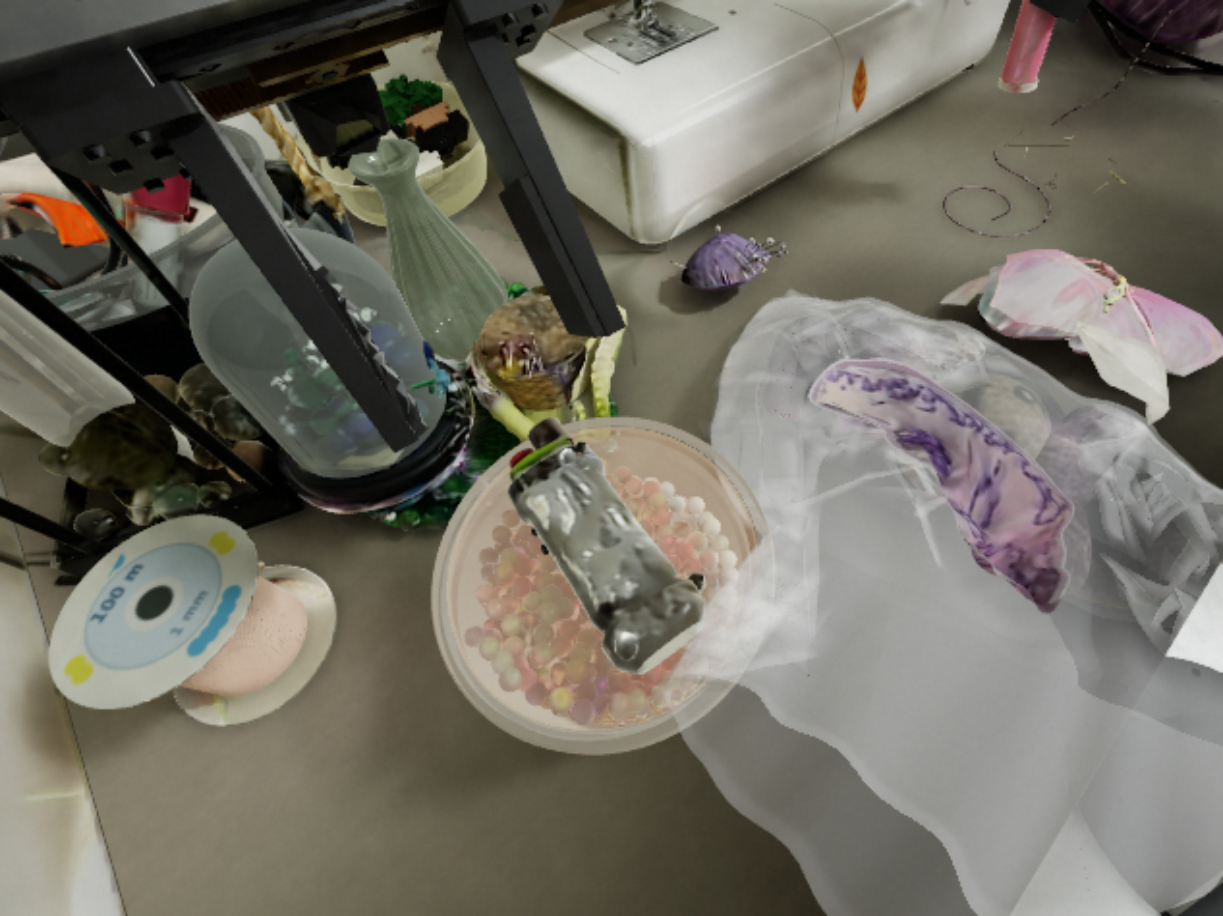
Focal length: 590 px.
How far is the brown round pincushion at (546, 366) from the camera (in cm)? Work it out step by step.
Actual size ≈ 5.8 cm
Endpoints: (502, 305), (571, 401)
Size in pixels = √((571 - 502)² + (401 - 305)²) = 118 px
Distance from the camera = focal length × actual size / size in pixels = 590 × 5.8 / 118 = 29.0 cm
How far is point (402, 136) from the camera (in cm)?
40.6
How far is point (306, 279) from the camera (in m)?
0.132
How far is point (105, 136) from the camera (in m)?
0.110
